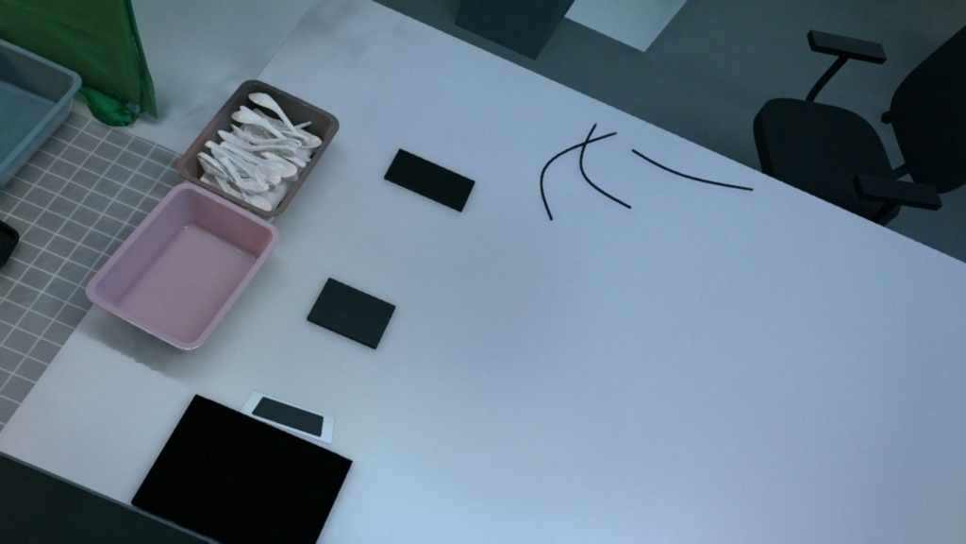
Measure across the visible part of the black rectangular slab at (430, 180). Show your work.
Actual size ≈ 18.9 cm
Edges: (391, 163), (468, 197)
Size in pixels = √((468 − 391)² + (197 − 163)²) = 84 px
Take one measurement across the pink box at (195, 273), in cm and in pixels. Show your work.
Actual size ≈ 23.4 cm
Edges: (135, 229), (234, 302)
Size in pixels = √((234 − 135)² + (302 − 229)²) = 123 px
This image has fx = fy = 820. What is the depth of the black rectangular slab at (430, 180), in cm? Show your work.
Distance from the camera = focal length × actual size / size in pixels = 820 × 18.9 / 84 = 184.5 cm
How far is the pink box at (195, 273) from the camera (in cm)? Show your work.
Distance from the camera = focal length × actual size / size in pixels = 820 × 23.4 / 123 = 156.0 cm
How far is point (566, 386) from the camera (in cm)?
167.5
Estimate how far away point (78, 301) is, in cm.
151.2
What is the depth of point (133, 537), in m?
2.02
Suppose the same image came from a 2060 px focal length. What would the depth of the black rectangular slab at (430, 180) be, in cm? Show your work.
Distance from the camera = focal length × actual size / size in pixels = 2060 × 18.9 / 84 = 463.5 cm
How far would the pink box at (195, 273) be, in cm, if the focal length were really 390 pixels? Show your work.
Distance from the camera = focal length × actual size / size in pixels = 390 × 23.4 / 123 = 74.2 cm
